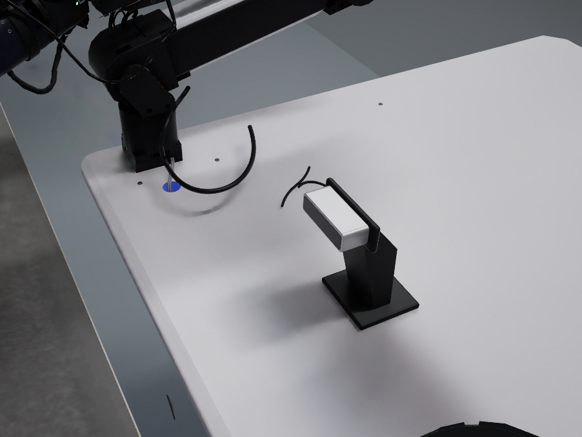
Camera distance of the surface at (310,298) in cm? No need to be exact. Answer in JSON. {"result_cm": 61}
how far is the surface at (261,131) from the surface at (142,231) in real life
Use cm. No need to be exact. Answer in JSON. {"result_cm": 22}
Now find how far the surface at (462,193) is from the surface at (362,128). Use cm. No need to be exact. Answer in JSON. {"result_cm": 16}
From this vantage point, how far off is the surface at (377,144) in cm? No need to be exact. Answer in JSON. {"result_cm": 80}
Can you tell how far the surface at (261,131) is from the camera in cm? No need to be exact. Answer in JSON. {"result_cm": 81}
